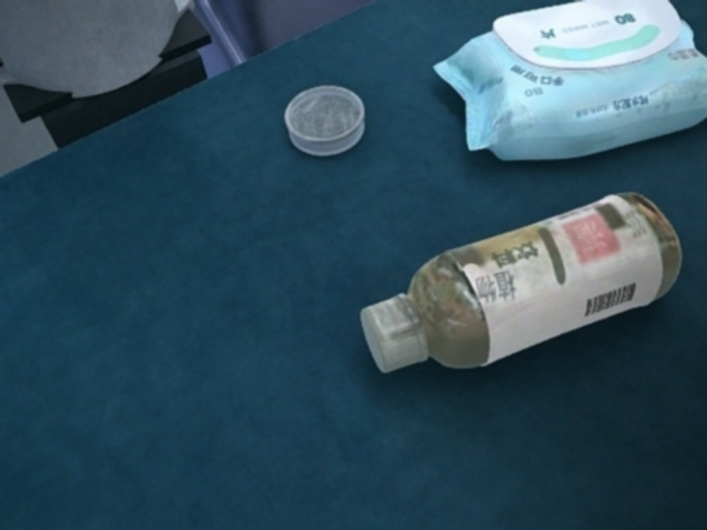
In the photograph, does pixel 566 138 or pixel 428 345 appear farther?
pixel 566 138

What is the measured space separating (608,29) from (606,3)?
0.030 metres

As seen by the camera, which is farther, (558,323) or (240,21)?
(240,21)

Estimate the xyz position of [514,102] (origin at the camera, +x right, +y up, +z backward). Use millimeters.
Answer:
(107, 108, -498)

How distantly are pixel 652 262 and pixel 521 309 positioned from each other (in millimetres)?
81

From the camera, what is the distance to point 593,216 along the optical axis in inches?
16.85

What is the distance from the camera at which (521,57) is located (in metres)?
0.515

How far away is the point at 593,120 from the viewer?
19.54 inches

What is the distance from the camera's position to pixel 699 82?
502 mm

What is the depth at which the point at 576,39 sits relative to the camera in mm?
520

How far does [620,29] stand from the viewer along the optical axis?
523mm

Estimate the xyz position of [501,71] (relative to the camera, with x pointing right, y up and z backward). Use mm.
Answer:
(102, 133, -514)

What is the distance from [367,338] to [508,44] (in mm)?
238

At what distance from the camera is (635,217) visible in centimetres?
42.3

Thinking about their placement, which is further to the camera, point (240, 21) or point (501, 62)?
point (240, 21)

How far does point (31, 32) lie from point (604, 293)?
46.2cm

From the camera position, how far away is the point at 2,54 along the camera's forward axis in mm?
602

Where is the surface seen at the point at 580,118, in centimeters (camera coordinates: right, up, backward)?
(15.0, 9.7, -49.5)

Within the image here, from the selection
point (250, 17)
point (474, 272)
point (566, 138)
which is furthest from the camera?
point (250, 17)

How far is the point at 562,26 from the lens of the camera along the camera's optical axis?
529 millimetres

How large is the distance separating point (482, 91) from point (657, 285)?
0.193 metres

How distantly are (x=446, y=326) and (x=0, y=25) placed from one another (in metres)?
0.427

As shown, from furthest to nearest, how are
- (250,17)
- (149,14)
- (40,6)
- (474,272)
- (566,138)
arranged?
(250,17) > (149,14) > (40,6) > (566,138) > (474,272)
